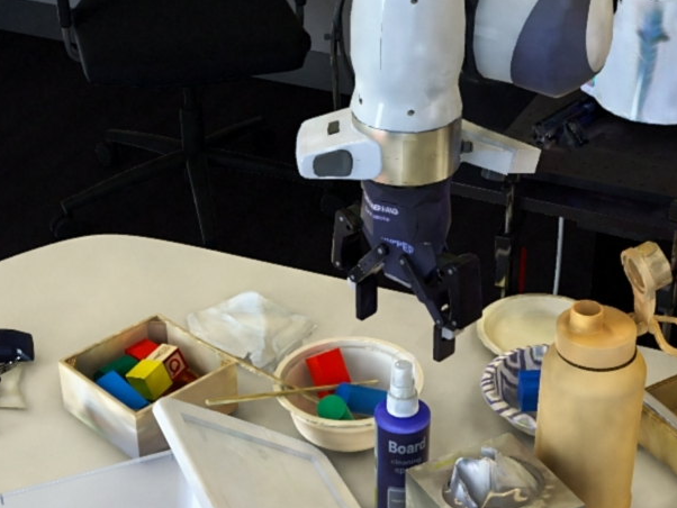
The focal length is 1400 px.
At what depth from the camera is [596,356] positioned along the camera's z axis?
1158mm

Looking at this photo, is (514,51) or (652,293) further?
(652,293)

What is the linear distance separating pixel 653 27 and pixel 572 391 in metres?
0.553

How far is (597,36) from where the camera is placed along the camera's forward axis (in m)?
1.064

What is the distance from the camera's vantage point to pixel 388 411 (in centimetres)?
122.9

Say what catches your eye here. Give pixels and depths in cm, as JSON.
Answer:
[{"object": "chair", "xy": [188, 32], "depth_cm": 303.9}, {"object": "white lid", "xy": [274, 488], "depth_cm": 125.8}]

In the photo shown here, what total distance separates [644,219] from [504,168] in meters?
0.441

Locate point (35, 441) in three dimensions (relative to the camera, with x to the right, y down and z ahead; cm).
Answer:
(-30.8, 19.1, 142.9)

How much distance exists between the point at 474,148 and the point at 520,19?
12.1 cm

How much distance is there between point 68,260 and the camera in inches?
68.36

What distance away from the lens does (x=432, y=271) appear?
114.8 centimetres

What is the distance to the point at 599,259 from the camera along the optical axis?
1.660 m

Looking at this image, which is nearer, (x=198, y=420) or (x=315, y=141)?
(x=315, y=141)

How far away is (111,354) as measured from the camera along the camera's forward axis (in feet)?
4.883

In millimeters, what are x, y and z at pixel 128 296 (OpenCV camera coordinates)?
(-248, 50, 1663)

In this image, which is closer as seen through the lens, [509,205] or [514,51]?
[514,51]

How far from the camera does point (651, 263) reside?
115.0 centimetres

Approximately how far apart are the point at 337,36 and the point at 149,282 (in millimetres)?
547
